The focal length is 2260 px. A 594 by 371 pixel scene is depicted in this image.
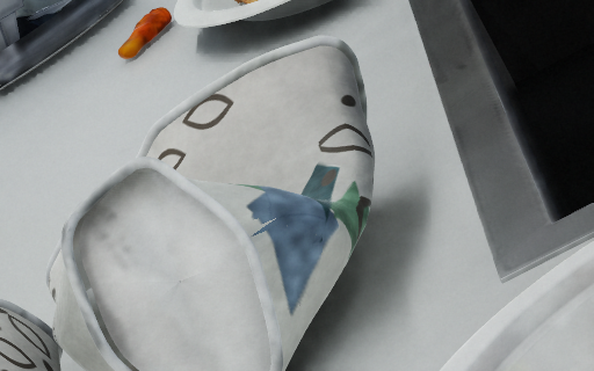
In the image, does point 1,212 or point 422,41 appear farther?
point 1,212

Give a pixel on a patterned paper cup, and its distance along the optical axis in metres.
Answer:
(140, 247), 0.536 metres

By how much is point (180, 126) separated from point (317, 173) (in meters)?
0.055

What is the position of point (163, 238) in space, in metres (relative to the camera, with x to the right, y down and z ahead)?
(-0.032, 0.013, 0.537)

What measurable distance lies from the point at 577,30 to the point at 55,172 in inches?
7.63

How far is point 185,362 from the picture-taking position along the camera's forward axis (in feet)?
1.754

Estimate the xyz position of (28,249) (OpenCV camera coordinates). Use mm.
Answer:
(-89, 21, 749)

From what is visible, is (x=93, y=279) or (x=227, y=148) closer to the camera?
(x=93, y=279)

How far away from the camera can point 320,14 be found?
2.705 ft

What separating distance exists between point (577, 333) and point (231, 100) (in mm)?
170

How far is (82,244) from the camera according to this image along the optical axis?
1.750ft

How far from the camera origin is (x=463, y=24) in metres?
0.719

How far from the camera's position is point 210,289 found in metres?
0.532

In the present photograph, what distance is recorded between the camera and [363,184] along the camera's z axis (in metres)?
0.563

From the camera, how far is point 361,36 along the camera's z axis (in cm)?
77.2

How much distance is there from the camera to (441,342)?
516 millimetres

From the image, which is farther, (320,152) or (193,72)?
(193,72)

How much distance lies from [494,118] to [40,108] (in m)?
0.332
